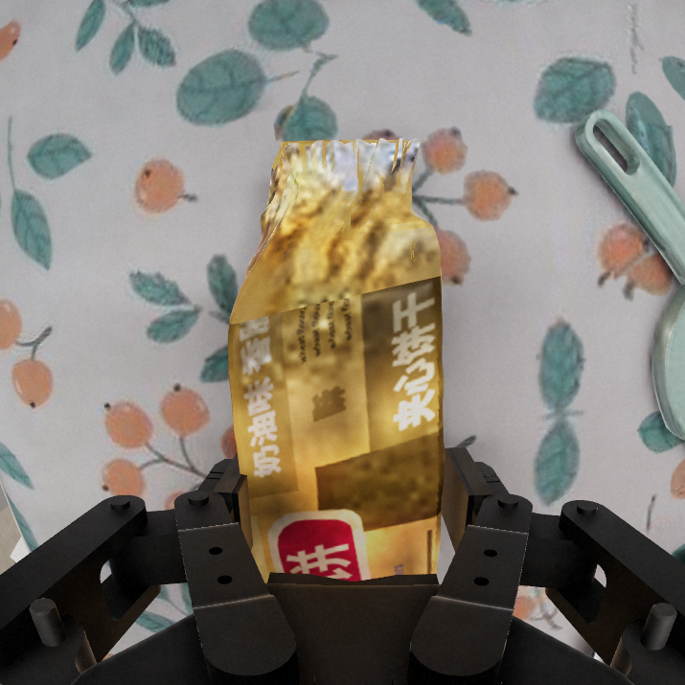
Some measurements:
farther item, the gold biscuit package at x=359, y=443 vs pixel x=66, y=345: Pixel x=66, y=345
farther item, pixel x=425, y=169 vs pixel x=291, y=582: Pixel x=425, y=169
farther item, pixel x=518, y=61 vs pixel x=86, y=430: Pixel x=86, y=430
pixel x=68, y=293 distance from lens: 7.2 inches
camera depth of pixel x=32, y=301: 7.2 inches
